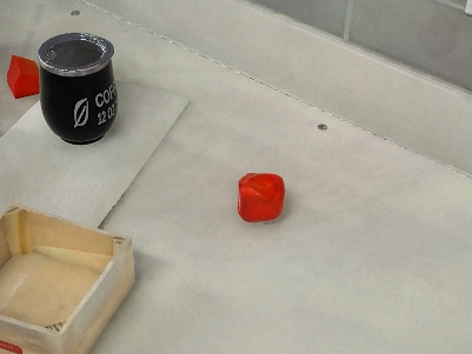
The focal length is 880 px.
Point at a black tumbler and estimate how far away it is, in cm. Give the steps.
Pixel: (94, 92)
Edge pixels: (40, 102), (117, 100)
Span in pixels = √((117 − 40)² + (102 − 100)²) = 77 px
Real span ≈ 8.7 cm
Depth = focal length × real span ÷ span in pixels = 880 × 8.7 ÷ 77 = 99.4 cm
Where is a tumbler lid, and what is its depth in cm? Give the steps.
Pixel: (74, 48)
Edge pixels: (38, 51), (113, 51)
Span in pixels = 113 − 38 = 75 px
Real span ≈ 8.3 cm
Depth = focal length × real span ÷ span in pixels = 880 × 8.3 ÷ 75 = 97.4 cm
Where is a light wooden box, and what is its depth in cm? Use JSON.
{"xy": [5, 312], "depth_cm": 84.9}
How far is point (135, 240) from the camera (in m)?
0.945
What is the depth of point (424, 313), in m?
0.901
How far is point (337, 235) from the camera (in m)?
0.977
